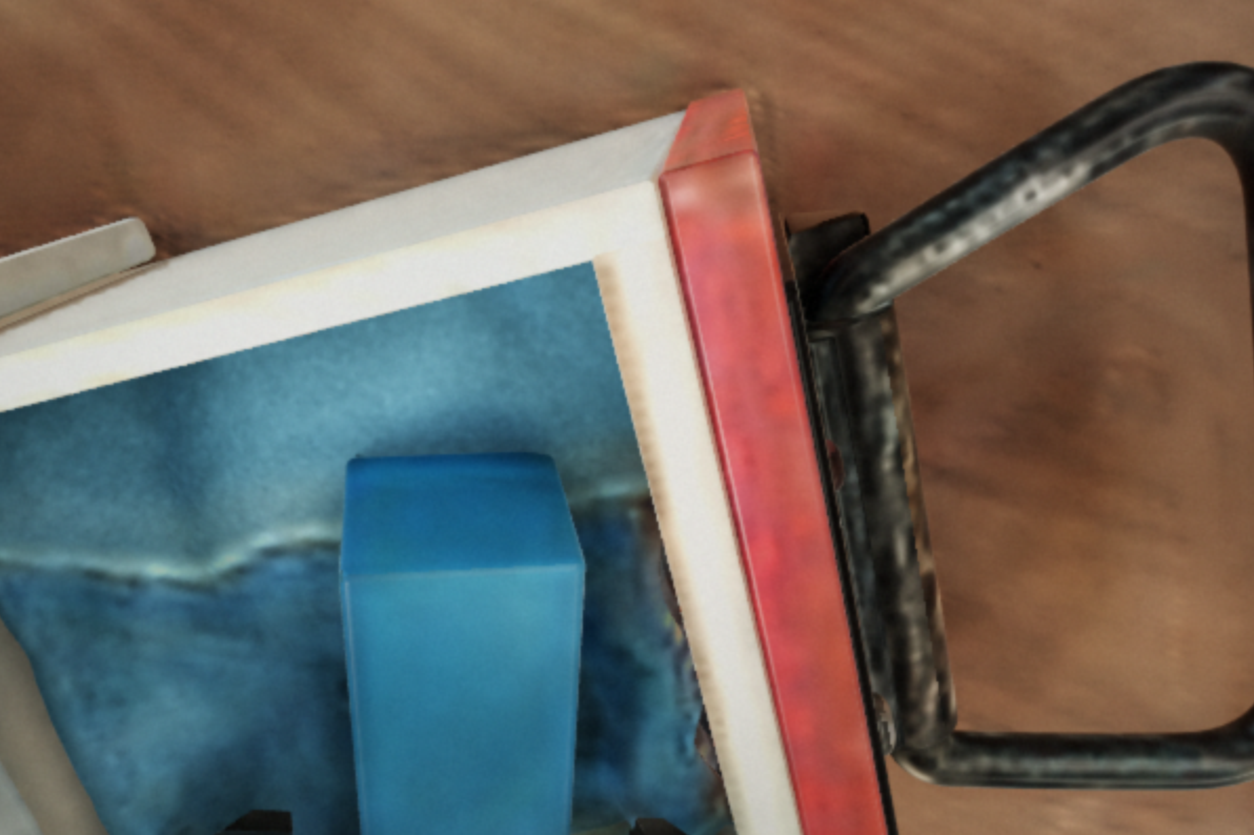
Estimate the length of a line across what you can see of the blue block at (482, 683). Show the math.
Actual span ≈ 2.8 cm
Opposite edges: (349, 688), (578, 680)
Span in pixels = √((578 − 349)² + (688 − 680)²) = 229 px
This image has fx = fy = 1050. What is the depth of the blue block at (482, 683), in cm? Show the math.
Distance = focal length × actual span ÷ span in pixels = 1050 × 2.8 ÷ 229 = 12.8 cm
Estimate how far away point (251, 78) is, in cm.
17.6
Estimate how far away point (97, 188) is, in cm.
18.9
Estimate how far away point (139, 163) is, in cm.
18.6
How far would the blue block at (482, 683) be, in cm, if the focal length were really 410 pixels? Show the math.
Distance = focal length × actual span ÷ span in pixels = 410 × 2.8 ÷ 229 = 5.0 cm
